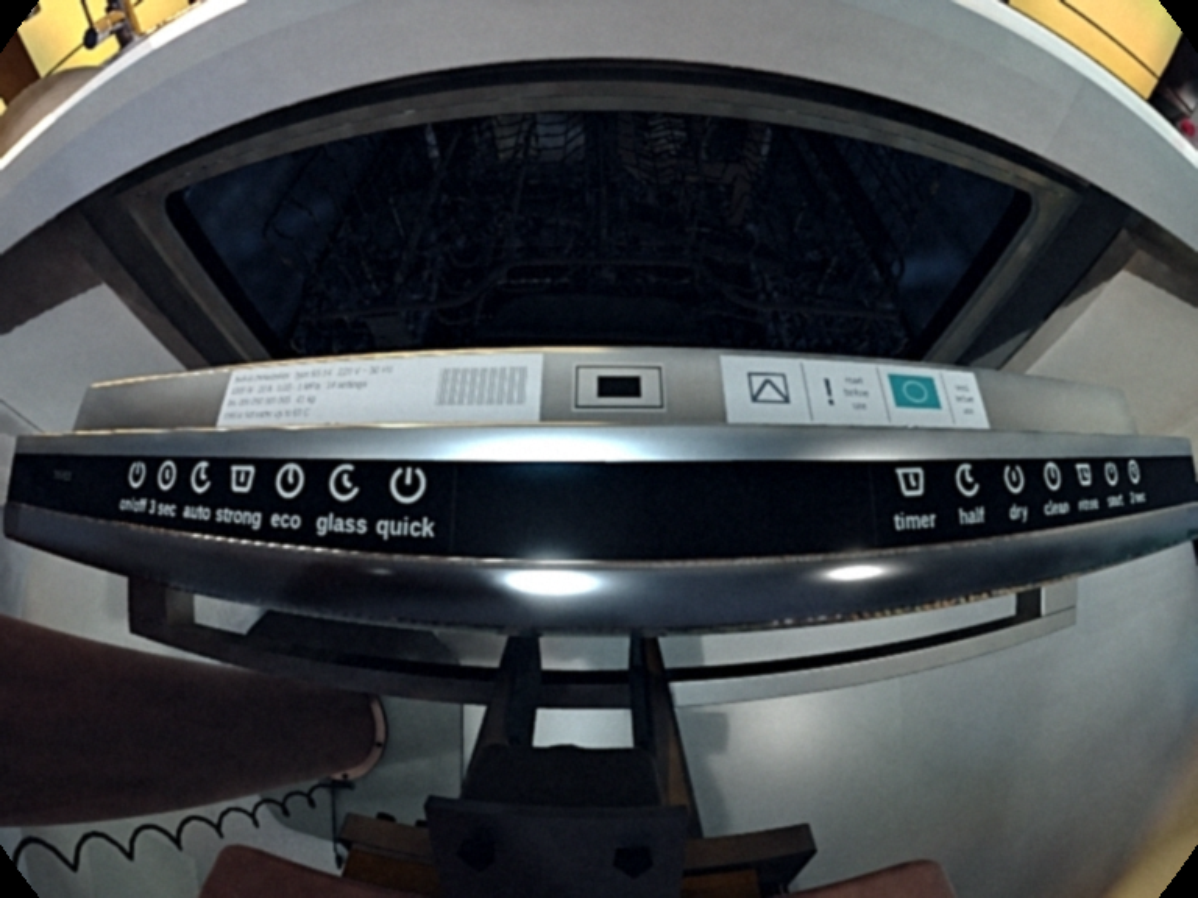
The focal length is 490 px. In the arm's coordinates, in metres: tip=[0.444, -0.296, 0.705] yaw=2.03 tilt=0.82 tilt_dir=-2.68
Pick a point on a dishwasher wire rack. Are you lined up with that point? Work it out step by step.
Dishwasher wire rack: pixel (651, 323)
Where the gripper would land if lowered straight down: (596, 667)
Gap right in the picture ≈ 0.047 m
Gap up in the picture ≈ 0.255 m
Picture right, in the arm's axes = (cos(yaw), sin(yaw)) = (cos(2.03), sin(2.03)) = (-0.443, 0.896)
Picture up, in the arm's axes = (-sin(yaw), cos(yaw)) = (-0.896, -0.443)
Move = gap right × picture right + gap up × picture up = 0.047 × (-0.443, 0.896) + 0.255 × (-0.896, -0.443) = (-0.249, -0.071) m
Target = tip + move = (0.444, -0.296) + (-0.249, -0.071) = (0.195, -0.367) m
Distance to move = √((-0.249)² + (-0.071)²) = 0.259 m
Lined up (within 0.02 m)? 0.259 ≥ 0.02, so no
